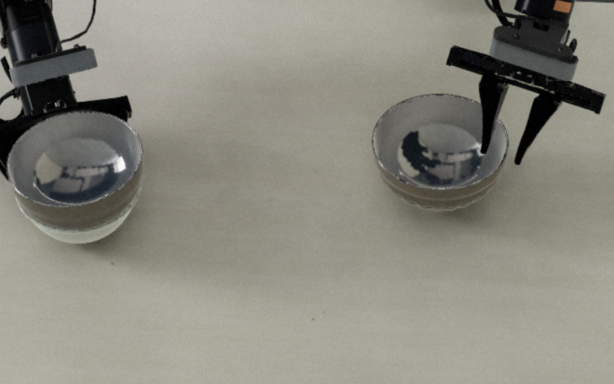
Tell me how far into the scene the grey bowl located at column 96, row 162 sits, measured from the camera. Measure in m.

2.26

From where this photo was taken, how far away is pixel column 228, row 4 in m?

2.49

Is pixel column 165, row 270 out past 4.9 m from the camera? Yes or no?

No

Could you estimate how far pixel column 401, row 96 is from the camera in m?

2.38

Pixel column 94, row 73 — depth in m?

2.42

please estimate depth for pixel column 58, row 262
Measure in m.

2.22

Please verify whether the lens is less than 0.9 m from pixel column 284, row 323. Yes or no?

No

